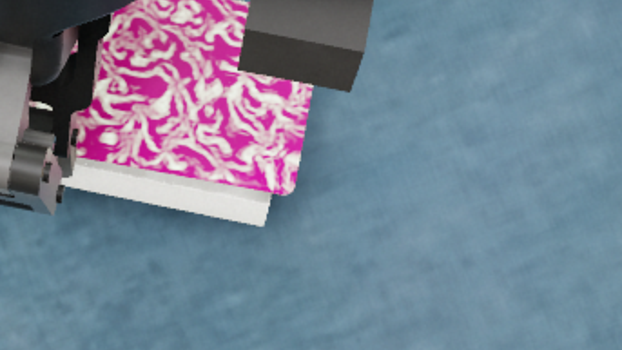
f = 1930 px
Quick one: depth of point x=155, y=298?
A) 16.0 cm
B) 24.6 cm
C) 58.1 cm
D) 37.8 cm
C
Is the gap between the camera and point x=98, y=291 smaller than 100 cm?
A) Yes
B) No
A
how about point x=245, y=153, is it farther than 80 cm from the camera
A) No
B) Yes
A
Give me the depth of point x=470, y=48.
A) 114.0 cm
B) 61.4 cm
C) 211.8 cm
B
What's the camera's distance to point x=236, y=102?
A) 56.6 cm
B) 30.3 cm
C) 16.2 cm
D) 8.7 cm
A
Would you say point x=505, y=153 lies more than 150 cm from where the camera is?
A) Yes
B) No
B
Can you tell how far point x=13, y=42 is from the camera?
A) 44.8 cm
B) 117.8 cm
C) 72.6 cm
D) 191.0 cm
A
